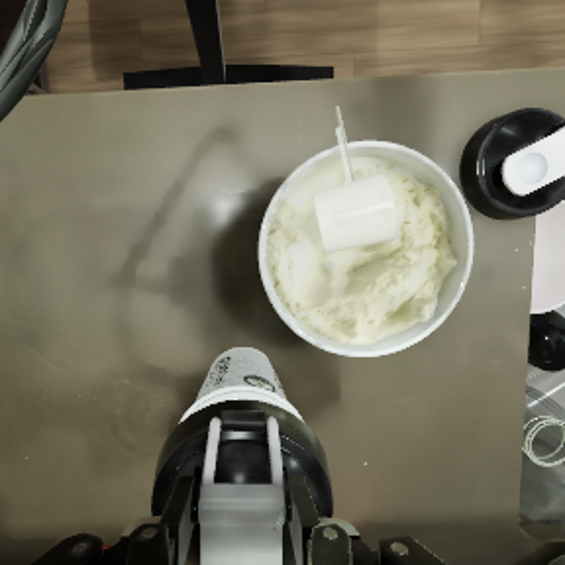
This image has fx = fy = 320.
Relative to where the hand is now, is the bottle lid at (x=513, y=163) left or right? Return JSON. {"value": "right"}
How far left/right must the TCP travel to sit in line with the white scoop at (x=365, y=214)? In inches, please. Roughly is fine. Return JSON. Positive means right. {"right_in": 3}
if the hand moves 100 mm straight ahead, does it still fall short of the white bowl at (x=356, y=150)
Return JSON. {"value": false}
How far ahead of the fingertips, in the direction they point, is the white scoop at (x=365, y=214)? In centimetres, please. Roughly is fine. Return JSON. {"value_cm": 4}
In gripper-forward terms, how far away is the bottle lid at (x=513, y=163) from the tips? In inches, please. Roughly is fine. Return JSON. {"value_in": 3}
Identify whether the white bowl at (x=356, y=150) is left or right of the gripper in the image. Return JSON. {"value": "right"}
